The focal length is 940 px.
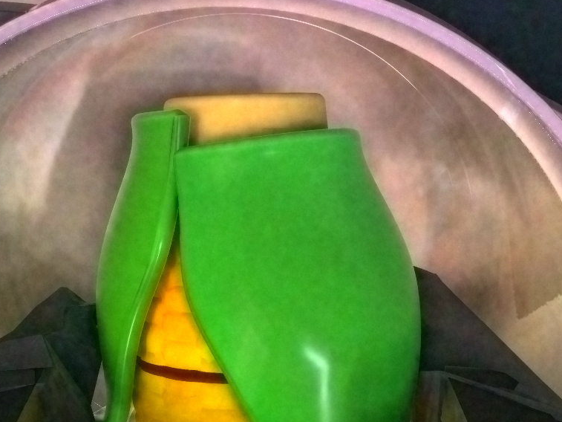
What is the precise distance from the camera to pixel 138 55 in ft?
0.551

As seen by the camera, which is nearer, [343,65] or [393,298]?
[393,298]

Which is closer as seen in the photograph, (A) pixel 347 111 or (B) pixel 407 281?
(B) pixel 407 281

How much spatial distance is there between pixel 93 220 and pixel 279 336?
0.071 meters

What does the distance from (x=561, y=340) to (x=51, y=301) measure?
81mm

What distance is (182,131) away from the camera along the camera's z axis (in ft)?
0.426

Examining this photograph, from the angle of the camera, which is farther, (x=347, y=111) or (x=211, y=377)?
(x=347, y=111)

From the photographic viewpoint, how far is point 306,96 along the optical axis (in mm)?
135

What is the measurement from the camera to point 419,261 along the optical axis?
0.183 m

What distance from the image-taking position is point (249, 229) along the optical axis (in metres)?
0.124

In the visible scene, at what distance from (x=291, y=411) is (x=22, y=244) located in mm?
82

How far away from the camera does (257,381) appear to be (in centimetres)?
12.0

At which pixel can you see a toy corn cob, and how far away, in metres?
(295, 286), 0.121 metres

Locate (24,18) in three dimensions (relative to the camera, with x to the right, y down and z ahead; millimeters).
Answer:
(-31, -23, 111)

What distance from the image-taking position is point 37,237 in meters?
0.181

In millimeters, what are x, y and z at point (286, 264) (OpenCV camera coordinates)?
(1, 7, 122)

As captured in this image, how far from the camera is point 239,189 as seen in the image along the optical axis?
0.126 m

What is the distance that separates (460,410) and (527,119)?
0.128 ft
